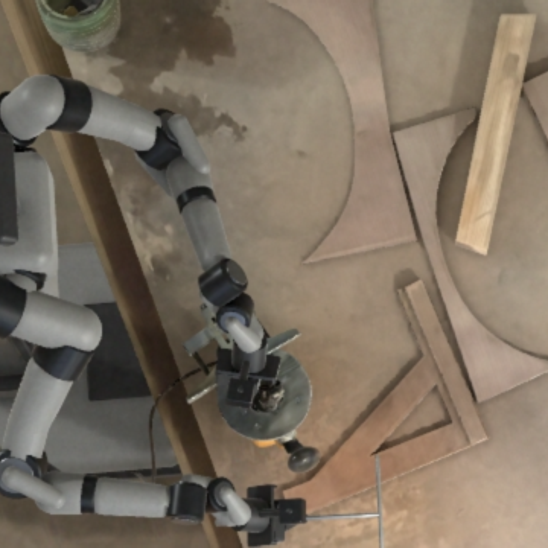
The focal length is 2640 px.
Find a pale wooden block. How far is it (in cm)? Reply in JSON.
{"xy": [500, 73], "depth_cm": 483.4}
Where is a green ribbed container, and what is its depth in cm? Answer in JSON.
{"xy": [104, 20], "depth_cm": 473.9}
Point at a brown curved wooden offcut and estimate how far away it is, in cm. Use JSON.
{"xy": [364, 215], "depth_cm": 480.8}
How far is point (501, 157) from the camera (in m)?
4.796
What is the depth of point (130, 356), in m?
5.322
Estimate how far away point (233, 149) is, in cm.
483.9
